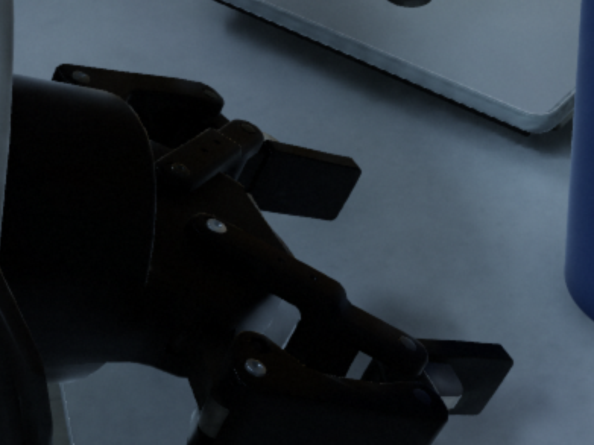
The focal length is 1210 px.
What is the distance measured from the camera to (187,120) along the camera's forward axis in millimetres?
378

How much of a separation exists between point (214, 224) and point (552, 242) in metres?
0.167

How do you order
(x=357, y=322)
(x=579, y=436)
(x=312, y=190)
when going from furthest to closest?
(x=312, y=190)
(x=579, y=436)
(x=357, y=322)

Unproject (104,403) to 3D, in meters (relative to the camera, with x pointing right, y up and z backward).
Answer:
(-0.059, -0.056, -0.373)

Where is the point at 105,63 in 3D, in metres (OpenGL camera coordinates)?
(-0.081, 0.068, -0.514)

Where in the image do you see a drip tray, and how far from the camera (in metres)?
[368,55], 0.481 metres

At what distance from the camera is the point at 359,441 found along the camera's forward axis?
274 mm

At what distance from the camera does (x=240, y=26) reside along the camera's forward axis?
534 millimetres

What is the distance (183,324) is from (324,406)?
40 millimetres

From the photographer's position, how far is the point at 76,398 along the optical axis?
14.74 inches

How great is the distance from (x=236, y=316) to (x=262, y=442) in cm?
3.3

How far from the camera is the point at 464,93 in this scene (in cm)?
45.9

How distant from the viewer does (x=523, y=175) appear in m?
0.454

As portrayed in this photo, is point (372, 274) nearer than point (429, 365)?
No

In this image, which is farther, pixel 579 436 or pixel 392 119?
pixel 392 119

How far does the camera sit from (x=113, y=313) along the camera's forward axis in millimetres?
269

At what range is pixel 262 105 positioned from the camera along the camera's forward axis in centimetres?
49.0

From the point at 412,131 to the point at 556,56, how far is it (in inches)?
2.47
